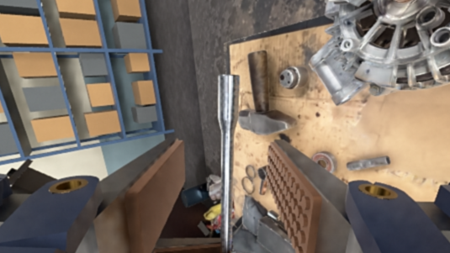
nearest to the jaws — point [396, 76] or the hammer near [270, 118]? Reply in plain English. Comparing distances from the fingertips to point [396, 76] and to the hammer near [270, 118], the shorter one belongs to point [396, 76].
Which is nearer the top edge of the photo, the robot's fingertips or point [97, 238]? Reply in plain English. The robot's fingertips are nearer the top of the photo than point [97, 238].
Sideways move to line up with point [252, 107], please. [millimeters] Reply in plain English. The arm's lateral step to align the jaws with point [252, 107] is 54 millimeters right.
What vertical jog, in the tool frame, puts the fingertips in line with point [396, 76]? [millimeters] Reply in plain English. In the tool frame, the vertical correction needed to align with point [396, 76] is 42 millimeters up.
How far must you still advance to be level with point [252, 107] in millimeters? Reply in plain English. Projected onto the approach axis, the distance from the fingertips to point [252, 107] comes to 386 millimeters.
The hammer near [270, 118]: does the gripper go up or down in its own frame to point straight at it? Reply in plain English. In the tool frame, pointing straight at the hammer near [270, 118] requires the gripper to move down.
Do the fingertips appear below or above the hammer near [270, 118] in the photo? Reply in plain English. The fingertips appear below the hammer near [270, 118] in the photo.
